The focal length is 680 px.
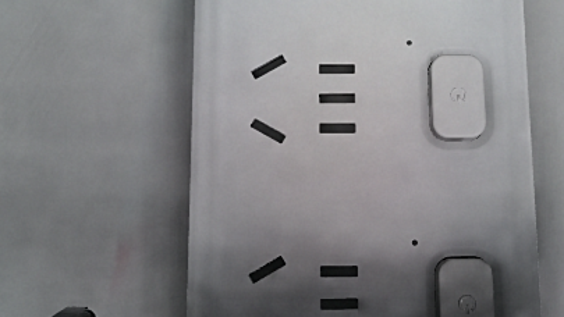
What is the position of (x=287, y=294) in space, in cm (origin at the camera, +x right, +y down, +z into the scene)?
(0.1, 2.7, 13.6)

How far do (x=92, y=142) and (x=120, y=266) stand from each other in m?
0.031

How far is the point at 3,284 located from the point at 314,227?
0.079 m

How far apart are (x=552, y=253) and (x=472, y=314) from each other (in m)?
0.041

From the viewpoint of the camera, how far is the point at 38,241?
0.168 m

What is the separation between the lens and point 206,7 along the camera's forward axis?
148 mm

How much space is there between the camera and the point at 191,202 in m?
0.143

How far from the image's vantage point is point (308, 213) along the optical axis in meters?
0.138

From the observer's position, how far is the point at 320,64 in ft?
0.470

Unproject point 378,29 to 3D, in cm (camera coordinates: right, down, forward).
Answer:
(2.0, -2.7, 14.3)

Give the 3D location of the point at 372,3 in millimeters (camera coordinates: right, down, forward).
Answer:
(19, -33, 144)

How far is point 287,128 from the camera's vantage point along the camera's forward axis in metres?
0.141

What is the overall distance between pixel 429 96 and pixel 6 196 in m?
0.104

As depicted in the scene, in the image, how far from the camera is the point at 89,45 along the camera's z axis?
17.6 cm

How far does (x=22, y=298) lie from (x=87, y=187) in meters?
0.030

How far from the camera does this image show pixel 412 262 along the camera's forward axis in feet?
0.443

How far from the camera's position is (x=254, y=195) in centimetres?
13.9

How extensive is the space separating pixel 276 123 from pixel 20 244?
72 millimetres
